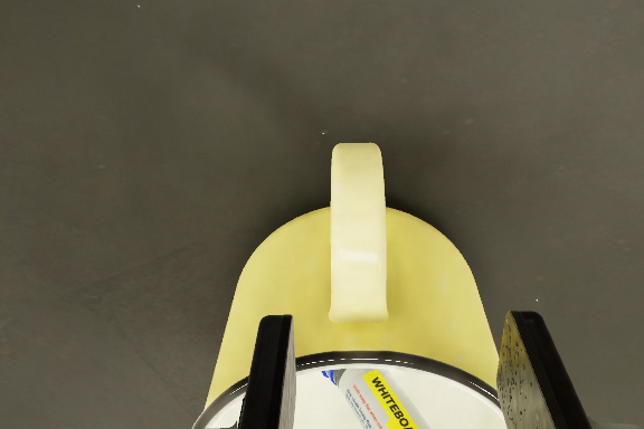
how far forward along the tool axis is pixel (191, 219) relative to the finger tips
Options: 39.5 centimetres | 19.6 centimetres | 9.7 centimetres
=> 9.7 centimetres
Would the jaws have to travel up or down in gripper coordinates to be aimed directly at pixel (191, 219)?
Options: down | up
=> down
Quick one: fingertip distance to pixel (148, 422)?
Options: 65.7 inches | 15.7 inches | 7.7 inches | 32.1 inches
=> 7.7 inches
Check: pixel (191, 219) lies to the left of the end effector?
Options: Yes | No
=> Yes
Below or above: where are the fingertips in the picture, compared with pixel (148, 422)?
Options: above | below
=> above
